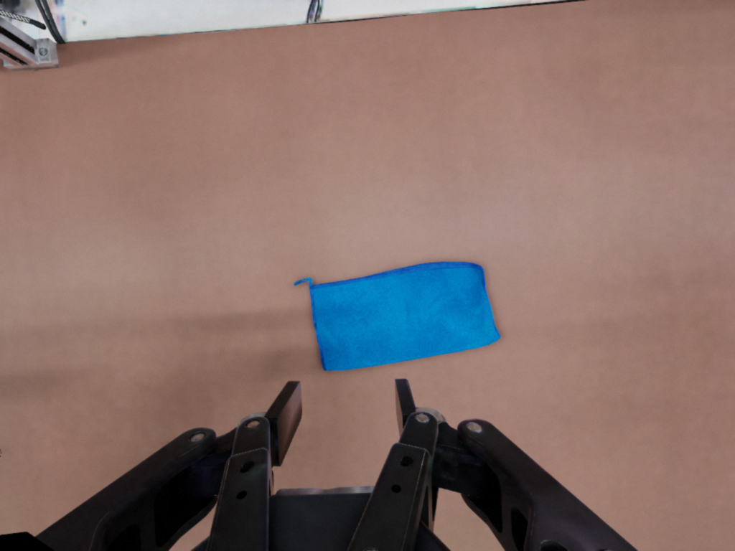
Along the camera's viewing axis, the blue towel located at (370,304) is 43.8 cm out.
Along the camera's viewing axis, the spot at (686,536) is 44.6 cm out.
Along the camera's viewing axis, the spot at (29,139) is 44.1 cm out.
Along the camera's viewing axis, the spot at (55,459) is 45.7 cm out.
